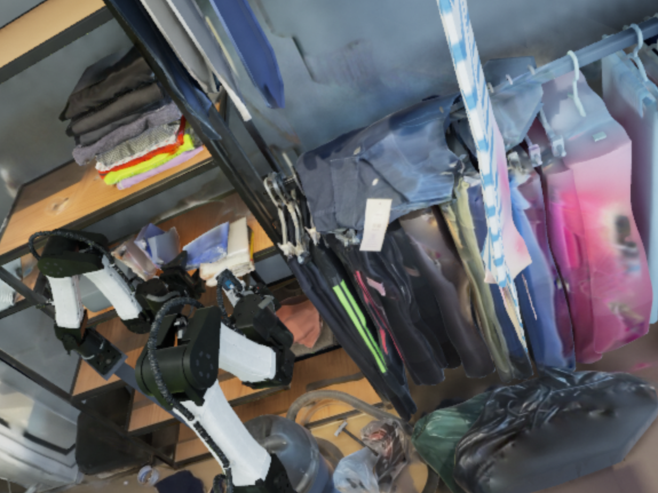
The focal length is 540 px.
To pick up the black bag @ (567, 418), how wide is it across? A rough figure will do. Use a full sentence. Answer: To fit around the black bag @ (567, 418), the fingers should spread 0.3 m.
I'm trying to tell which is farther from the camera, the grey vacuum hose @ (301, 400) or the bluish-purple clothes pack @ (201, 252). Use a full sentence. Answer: Checking the grey vacuum hose @ (301, 400) against the bluish-purple clothes pack @ (201, 252), the farther from the camera turns out to be the grey vacuum hose.
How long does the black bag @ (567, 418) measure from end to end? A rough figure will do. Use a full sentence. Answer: The real-world length of the black bag @ (567, 418) comes to approximately 0.6 m.
